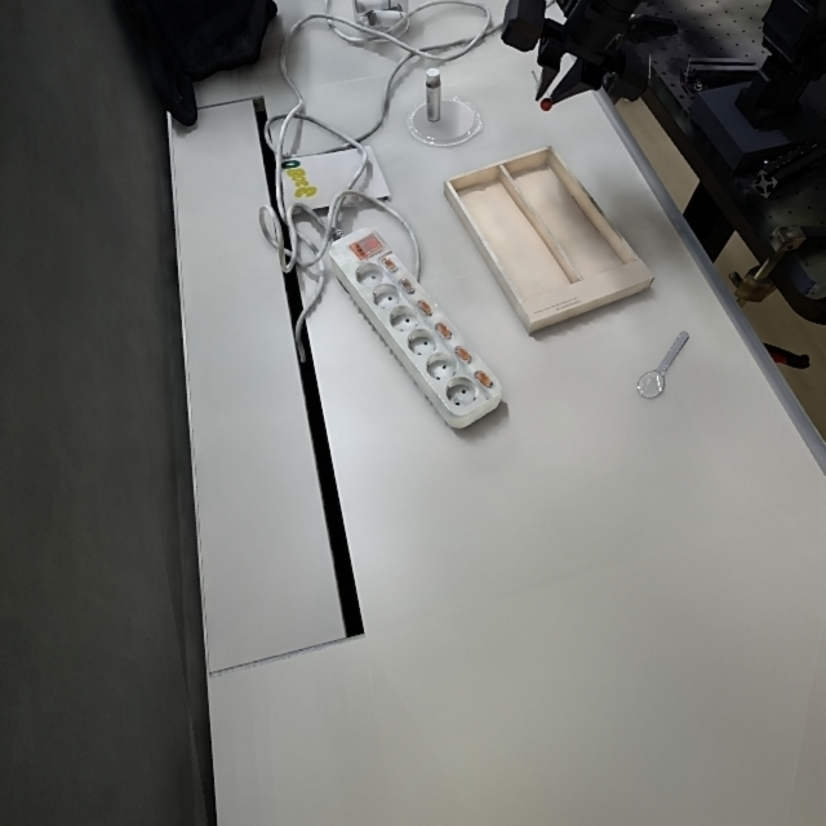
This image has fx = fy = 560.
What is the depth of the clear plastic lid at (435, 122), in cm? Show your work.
True size ~ 12.2 cm
Edge pixels: (407, 128), (478, 114)
Size in the image = sqrt((478 - 407)**2 + (128 - 114)**2) = 72 px
Depth = focal length * true size / size in the image = 560 * 12.2 / 72 = 94.9 cm
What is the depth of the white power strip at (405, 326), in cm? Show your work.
True size ~ 8.0 cm
Edge pixels: (386, 341), (436, 304)
Size in the image = sqrt((436 - 386)**2 + (341 - 304)**2) = 62 px
Depth = focal length * true size / size in the image = 560 * 8.0 / 62 = 72.3 cm
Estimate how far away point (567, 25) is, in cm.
63.5
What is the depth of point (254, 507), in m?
0.65
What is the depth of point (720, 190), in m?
0.84
